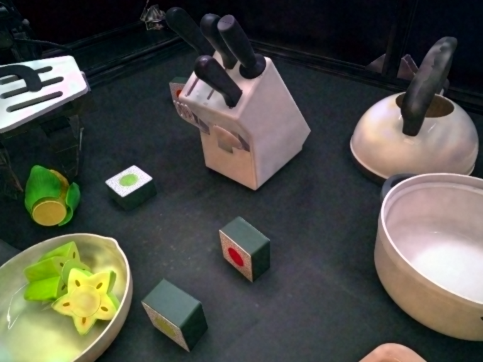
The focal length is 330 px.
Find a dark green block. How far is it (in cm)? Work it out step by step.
Pixel: (188, 330)
Edge pixels: (148, 292), (203, 333)
Size in the image = √((203 - 148)² + (333 - 292)²) = 69 px
Actual size ≈ 5.0 cm
Depth = focal length · actual size / size in the image = 330 · 5.0 / 69 = 23.9 cm
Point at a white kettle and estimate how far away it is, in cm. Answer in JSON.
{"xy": [416, 137], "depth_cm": 31.2}
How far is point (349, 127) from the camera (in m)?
0.433
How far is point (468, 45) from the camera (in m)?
0.427
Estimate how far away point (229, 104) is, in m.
0.274
